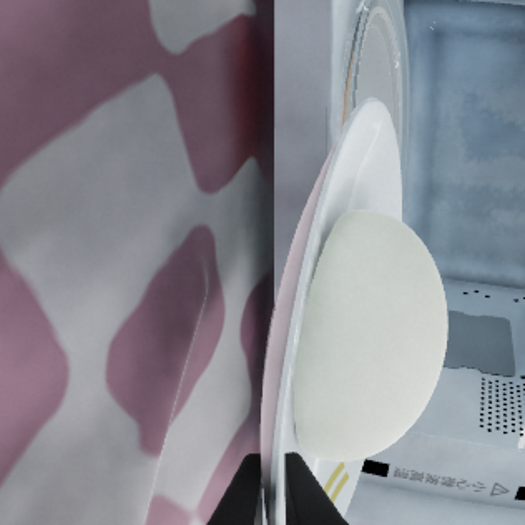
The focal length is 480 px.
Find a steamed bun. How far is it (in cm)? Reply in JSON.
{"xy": [371, 260], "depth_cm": 12.8}
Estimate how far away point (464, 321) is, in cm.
37.7
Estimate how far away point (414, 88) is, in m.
0.425
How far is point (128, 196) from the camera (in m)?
0.161
